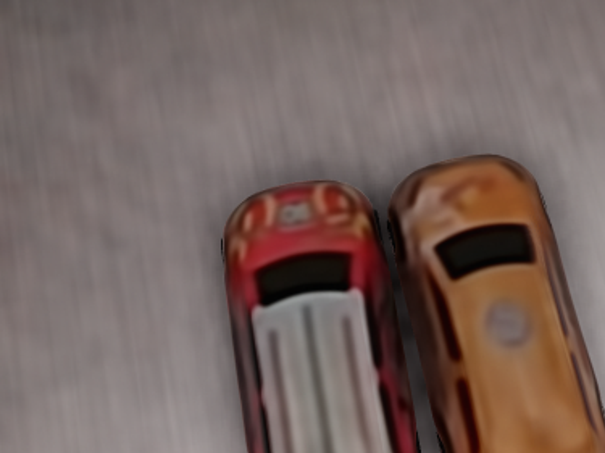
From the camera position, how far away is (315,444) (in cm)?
14.8

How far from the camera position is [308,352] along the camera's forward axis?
0.500 feet

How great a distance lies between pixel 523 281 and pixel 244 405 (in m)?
0.052

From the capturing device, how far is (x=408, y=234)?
0.545ft

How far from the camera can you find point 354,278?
0.159 meters

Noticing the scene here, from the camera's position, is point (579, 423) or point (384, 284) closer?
point (579, 423)

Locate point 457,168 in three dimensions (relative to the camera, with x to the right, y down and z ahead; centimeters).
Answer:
(2.8, -1.1, 17.1)

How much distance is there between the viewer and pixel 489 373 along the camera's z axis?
0.148 metres

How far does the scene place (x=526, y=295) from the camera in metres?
0.151

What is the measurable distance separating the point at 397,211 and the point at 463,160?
16 millimetres

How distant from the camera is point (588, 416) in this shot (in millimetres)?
146

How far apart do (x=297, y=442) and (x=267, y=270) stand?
0.101 feet

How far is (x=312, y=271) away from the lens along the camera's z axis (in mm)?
161

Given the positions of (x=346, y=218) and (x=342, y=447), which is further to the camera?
(x=346, y=218)

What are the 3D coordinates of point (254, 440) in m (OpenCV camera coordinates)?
(-0.008, 0.036, 0.159)

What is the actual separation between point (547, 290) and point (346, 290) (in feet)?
0.110
